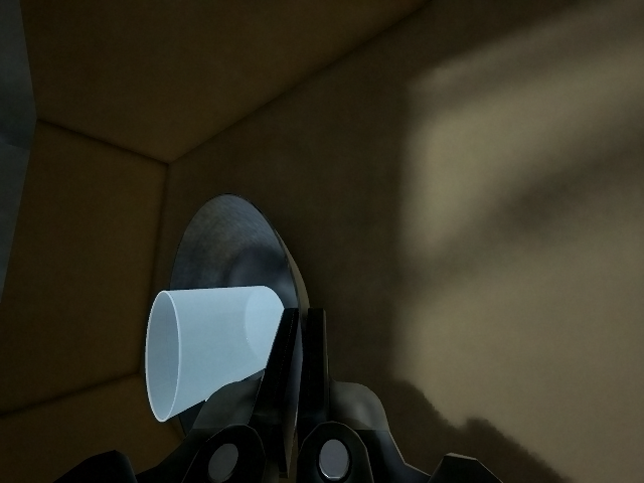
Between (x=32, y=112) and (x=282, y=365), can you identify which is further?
(x=32, y=112)

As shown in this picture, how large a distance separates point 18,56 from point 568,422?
40.8 cm

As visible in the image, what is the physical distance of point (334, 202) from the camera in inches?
4.36

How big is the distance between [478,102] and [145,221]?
0.37 meters

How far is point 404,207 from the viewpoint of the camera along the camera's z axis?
88 millimetres

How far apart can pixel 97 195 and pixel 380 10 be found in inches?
13.31

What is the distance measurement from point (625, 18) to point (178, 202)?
1.101 ft

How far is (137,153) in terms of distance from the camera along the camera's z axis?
27.1cm

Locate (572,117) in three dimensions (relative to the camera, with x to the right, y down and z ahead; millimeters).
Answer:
(76, -38, 61)

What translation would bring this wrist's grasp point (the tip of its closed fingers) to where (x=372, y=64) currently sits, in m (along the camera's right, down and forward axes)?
(0.034, -0.126, 0.027)

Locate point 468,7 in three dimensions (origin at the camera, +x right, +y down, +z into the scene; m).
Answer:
(0.059, -0.095, 0.082)

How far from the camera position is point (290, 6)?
0.10 metres

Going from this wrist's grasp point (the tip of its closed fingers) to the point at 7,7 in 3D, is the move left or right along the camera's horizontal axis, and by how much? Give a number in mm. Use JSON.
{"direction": "left", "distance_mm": 206}

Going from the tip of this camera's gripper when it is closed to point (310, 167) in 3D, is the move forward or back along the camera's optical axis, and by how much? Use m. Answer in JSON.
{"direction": "forward", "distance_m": 0.046}

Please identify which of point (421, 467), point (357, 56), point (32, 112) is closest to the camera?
point (421, 467)

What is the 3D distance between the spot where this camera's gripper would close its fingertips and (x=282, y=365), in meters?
0.03

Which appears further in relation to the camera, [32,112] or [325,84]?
[32,112]

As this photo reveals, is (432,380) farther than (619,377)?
Yes

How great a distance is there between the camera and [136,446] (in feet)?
0.58

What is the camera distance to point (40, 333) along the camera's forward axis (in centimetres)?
21.3

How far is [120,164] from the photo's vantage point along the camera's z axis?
0.846ft

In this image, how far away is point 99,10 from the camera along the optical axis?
106 millimetres

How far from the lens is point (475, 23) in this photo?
0.08m

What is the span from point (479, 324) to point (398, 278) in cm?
3.0

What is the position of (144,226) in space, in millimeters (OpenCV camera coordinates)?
(-246, -20, 278)

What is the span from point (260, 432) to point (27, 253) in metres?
0.33

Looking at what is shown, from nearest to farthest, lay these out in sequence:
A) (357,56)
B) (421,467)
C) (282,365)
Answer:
(282,365) < (421,467) < (357,56)
